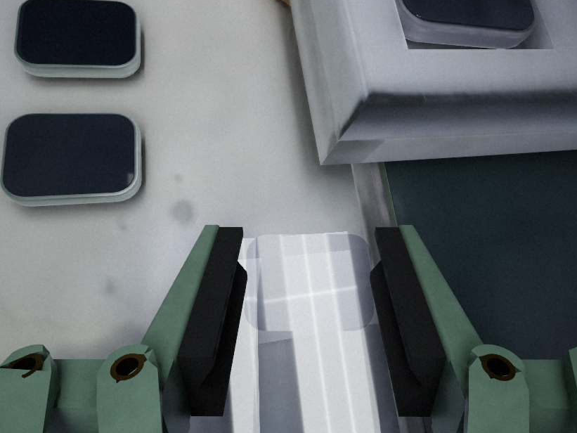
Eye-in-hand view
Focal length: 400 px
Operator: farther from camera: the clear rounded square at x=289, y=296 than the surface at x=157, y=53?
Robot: nope
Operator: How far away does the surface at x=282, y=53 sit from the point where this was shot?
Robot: 20.1 cm
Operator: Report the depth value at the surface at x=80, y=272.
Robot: 15.5 cm
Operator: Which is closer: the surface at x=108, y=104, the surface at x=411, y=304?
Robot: the surface at x=411, y=304
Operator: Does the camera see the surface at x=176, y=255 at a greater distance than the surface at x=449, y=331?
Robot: yep
